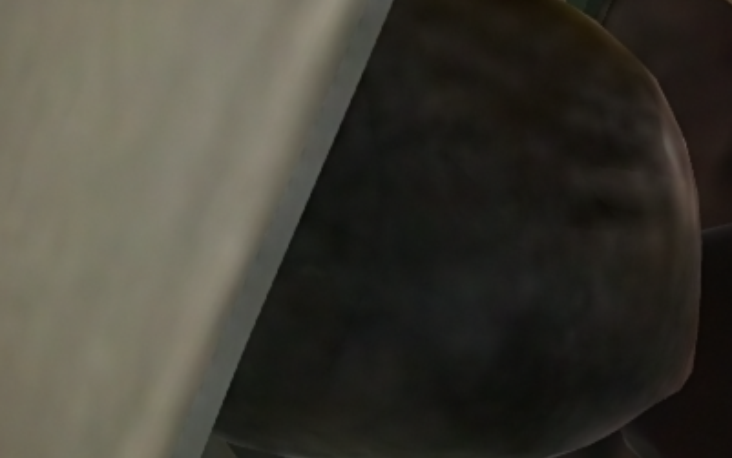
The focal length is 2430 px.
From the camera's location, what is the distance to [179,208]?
0.194 meters

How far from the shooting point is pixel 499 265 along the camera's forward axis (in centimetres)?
33.3

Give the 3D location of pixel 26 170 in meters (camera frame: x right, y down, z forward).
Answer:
(-0.030, -0.005, 0.215)

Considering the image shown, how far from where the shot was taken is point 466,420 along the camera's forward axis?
0.339 meters

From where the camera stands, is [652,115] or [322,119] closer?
[322,119]

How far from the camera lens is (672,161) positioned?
0.353 metres

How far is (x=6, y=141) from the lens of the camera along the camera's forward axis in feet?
0.721

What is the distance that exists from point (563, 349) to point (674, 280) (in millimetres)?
23

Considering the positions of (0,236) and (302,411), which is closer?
(0,236)

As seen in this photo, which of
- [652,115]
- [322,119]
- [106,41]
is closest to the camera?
[322,119]

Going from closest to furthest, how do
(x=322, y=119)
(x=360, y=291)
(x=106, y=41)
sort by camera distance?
(x=322, y=119) → (x=106, y=41) → (x=360, y=291)

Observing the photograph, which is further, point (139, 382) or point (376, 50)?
point (376, 50)

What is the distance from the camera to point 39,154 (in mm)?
214

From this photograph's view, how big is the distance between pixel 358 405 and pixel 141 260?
0.477 feet

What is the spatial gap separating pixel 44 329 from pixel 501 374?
13.6cm

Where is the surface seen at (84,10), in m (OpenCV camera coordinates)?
(-0.025, -0.019, 0.212)

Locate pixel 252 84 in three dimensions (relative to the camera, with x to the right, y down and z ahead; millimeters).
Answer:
(-9, -11, 188)

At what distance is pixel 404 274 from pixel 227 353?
0.474 feet

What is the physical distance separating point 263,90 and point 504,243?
0.149 metres

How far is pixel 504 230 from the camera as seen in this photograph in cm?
33.3

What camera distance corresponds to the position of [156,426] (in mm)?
192

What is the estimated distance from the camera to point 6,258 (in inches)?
8.50
